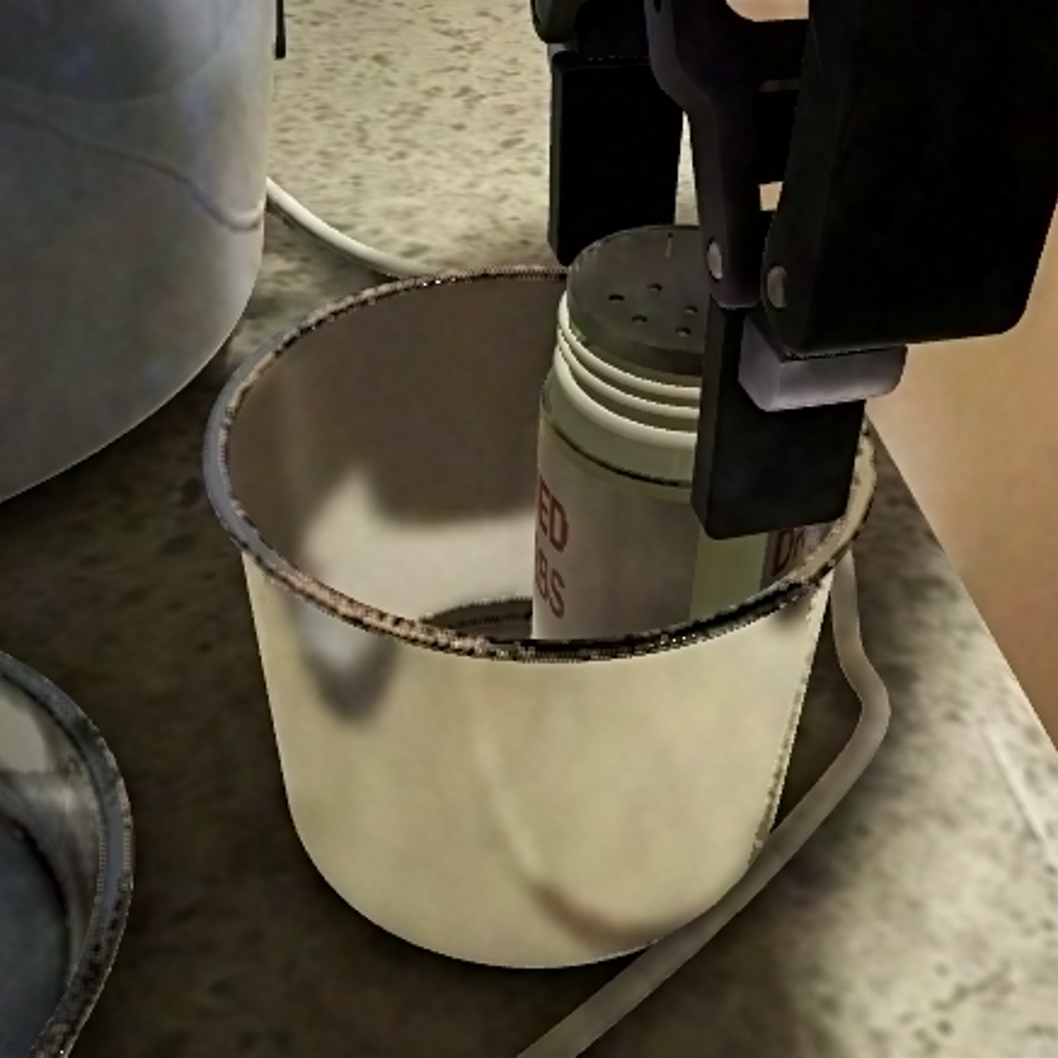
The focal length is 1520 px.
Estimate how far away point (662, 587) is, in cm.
23.8
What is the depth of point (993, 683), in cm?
32.3
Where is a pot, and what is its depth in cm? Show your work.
Location: (473, 846)
Opposite edges: (223, 524), (801, 702)
Apparent size = √((801 - 223)² + (702 - 524)²) = 605 px
Actual size ≈ 9.2 cm
Distance from the camera = focal length · actual size / apparent size = 1520 · 9.2 / 605 = 23.1 cm
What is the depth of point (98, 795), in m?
0.244
